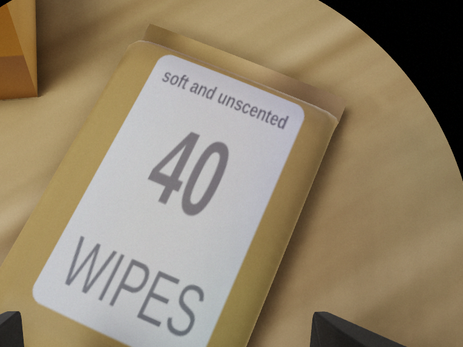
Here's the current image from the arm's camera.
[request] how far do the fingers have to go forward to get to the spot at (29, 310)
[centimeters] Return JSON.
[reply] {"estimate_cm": 4}
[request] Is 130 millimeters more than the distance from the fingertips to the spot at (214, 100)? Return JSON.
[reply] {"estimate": true}
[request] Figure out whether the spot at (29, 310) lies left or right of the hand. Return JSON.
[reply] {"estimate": "left"}
